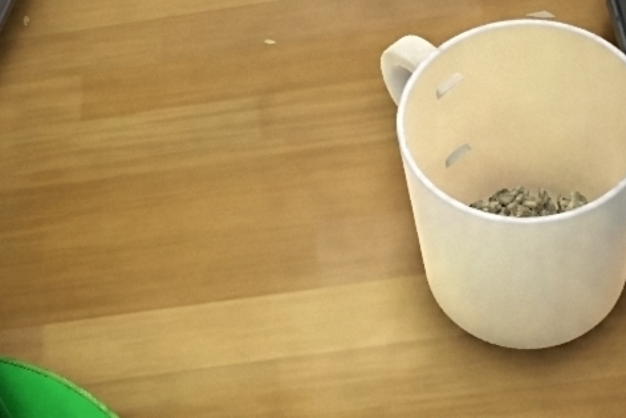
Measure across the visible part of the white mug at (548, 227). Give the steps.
Physical span ≈ 10.0 cm
Edge pixels: (503, 21), (573, 339)
Apparent span = √((573 − 503)² + (339 − 21)²) = 326 px
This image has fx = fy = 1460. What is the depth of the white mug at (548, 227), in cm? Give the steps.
Distance from the camera = focal length × physical span / apparent span = 1460 × 10.0 / 326 = 44.8 cm
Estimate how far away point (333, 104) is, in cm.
52.7
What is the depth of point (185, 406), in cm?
46.5
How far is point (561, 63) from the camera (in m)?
0.44
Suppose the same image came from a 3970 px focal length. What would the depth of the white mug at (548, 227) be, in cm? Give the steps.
Distance from the camera = focal length × physical span / apparent span = 3970 × 10.0 / 326 = 121.8 cm
